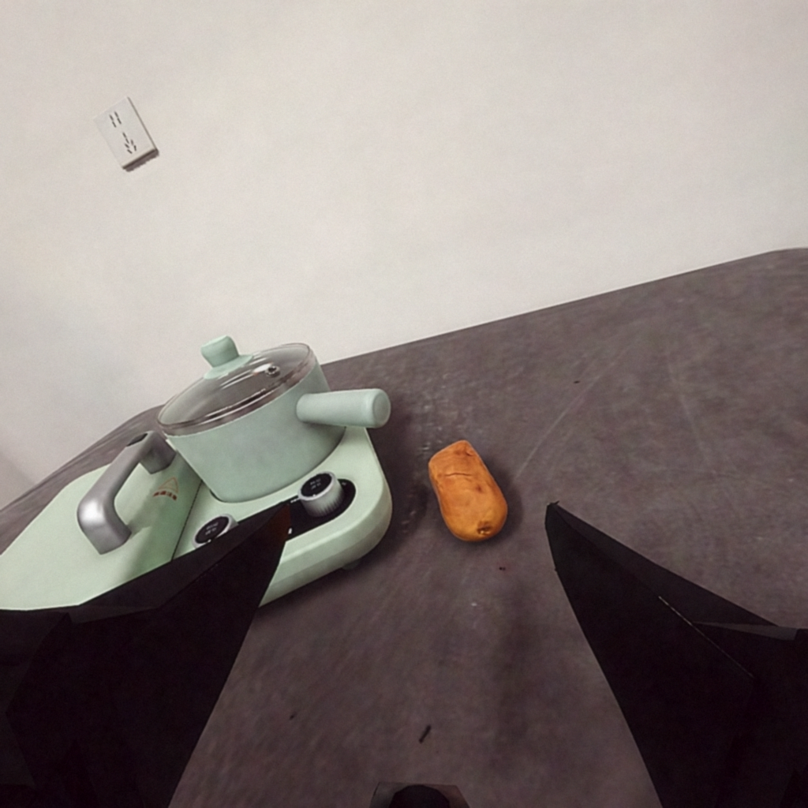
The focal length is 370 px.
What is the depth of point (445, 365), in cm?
59.9
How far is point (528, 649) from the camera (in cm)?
21.8
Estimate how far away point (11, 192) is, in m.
0.74
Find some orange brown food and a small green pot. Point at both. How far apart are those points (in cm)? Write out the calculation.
Orange brown food: at (480, 519), depth: about 26.5 cm
Small green pot: at (311, 420), depth: about 33.1 cm
Offset in the image plane: about 15.4 cm
Depth offset = 33.1 - 26.5 = 6.6 cm
Total distance = sqrt(offset in the image plane^2 + depth offset^2) = sqrt(15.4^2 + 6.6^2) = 16.8 cm
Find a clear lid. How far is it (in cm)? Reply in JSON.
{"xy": [203, 398], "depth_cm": 31.8}
